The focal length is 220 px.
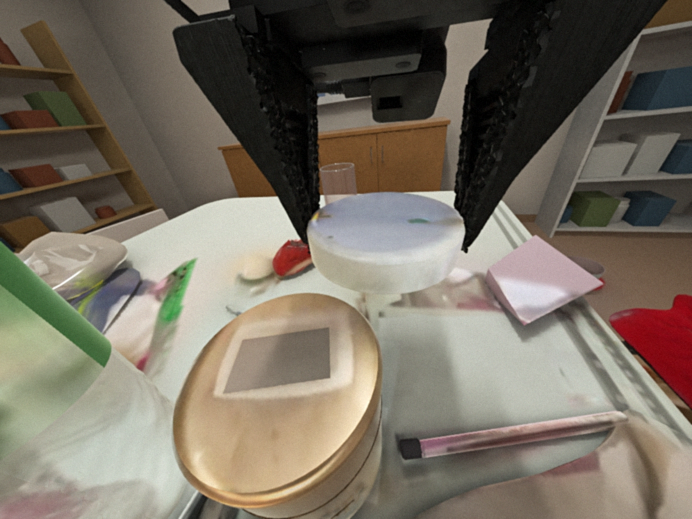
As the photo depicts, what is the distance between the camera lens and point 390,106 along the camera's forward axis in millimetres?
147

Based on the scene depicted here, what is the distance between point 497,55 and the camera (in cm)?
7.4

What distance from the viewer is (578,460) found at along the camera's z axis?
0.119m

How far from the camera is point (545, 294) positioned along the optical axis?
0.683ft

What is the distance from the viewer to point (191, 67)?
0.062m

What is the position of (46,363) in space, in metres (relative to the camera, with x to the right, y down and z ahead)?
(-0.105, 0.036, 0.078)

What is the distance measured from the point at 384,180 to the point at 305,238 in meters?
1.719

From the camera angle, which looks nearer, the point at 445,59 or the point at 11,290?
the point at 11,290

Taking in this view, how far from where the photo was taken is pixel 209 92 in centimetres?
6.6

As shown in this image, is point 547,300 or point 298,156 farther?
point 547,300

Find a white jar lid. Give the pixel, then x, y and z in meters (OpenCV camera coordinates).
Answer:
[374, 229], at (0.011, -0.012, 0.089)

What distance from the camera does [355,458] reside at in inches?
3.29

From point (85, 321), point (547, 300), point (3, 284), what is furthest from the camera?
point (547, 300)

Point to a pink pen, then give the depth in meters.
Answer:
[561,425], 0.135 meters

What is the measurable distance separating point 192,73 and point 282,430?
0.378ft

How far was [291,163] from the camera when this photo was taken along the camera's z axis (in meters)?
0.085

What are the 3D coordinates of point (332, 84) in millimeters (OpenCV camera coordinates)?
(-9, -113, 143)

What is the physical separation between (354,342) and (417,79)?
143 millimetres

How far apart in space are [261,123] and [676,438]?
10.55 inches
